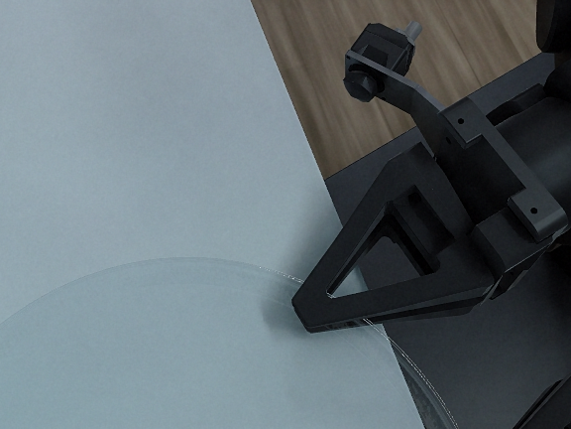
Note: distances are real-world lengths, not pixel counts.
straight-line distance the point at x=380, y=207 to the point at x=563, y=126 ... 0.084 metres
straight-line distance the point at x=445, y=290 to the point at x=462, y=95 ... 1.056 metres
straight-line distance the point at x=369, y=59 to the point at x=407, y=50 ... 0.019 metres
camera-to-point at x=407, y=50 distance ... 0.335 metres
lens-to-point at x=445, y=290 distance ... 0.281 metres
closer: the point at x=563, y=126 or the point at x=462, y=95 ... The point at x=563, y=126
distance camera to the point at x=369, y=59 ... 0.336 metres
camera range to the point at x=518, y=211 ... 0.261 metres
